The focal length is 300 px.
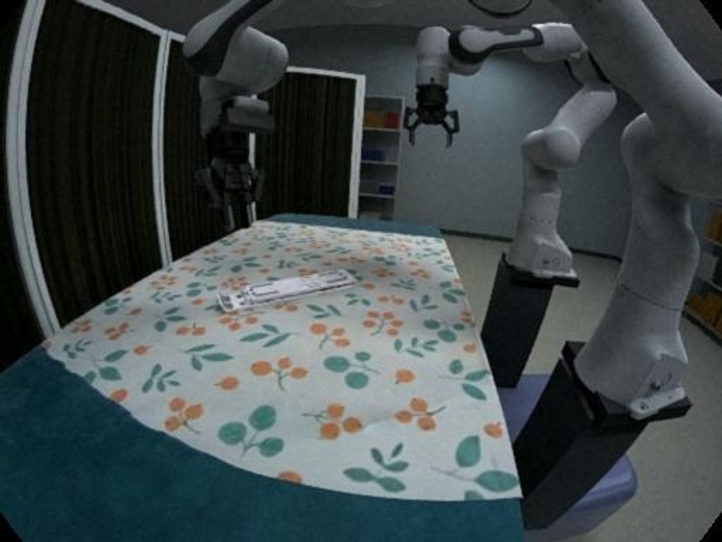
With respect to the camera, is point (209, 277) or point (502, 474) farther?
point (209, 277)

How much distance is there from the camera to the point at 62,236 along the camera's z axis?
480 millimetres

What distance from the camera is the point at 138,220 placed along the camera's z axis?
808 mm

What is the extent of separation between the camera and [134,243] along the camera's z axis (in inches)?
31.34

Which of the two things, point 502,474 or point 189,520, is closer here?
point 189,520

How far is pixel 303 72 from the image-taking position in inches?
54.18

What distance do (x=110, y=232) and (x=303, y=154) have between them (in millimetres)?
1130

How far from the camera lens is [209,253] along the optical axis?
747 mm

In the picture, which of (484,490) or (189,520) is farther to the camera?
(484,490)

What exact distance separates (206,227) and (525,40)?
135.2 cm

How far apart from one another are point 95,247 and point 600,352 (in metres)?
1.131

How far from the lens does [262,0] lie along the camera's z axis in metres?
0.246

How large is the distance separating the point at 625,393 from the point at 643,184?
26.7 cm

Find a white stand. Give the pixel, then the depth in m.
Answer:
[310, 287], 0.559 m

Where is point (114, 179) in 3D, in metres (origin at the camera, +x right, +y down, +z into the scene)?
(-0.743, -0.275, 0.658)

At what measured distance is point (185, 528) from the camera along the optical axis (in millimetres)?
148

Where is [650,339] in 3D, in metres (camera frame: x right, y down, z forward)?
(0.352, 0.083, 0.234)

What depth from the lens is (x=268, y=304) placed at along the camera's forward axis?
514 mm
